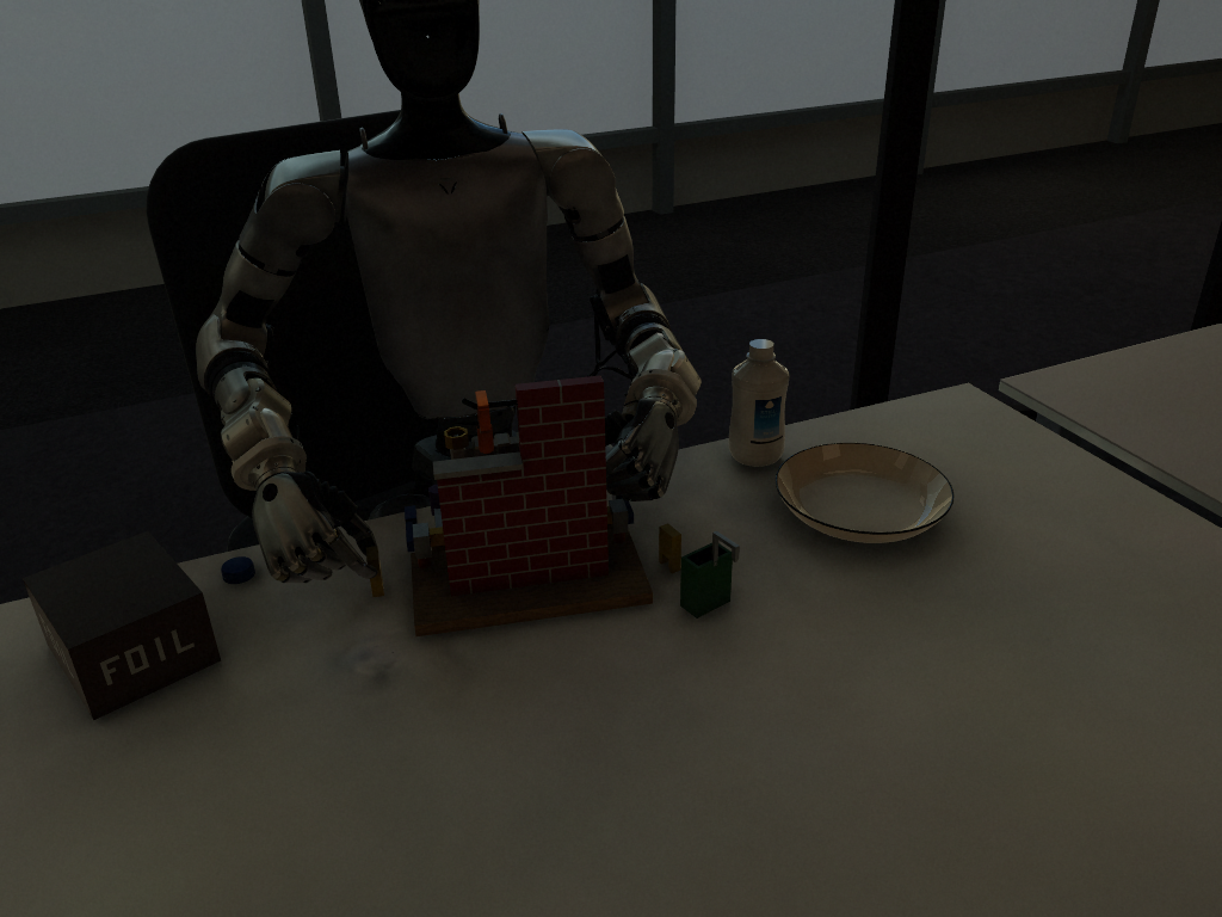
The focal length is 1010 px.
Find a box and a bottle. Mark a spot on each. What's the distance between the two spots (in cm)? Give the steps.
Box: pixel (135, 613), depth ≈ 83.3 cm
Bottle: pixel (757, 420), depth ≈ 113.5 cm
Gap across the image ≈ 58.0 cm
Depth gap = 113.5 − 83.3 = 30.2 cm
Total distance = √(gap across the image² + depth gap²) = √(58.0² + 30.2²) = 65.4 cm
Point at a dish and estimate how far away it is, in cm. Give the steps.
Location: (846, 504)
Edges: (778, 493), (953, 493)
Span in pixels = 953 − 778 = 175 px
Physical span ≈ 18.1 cm
Distance = focal length × physical span / span in pixels = 1010 × 18.1 / 175 = 104.5 cm
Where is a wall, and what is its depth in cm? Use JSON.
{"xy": [536, 545], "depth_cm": 93.7}
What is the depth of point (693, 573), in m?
0.913
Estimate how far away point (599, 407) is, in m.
0.880
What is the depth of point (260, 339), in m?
1.106
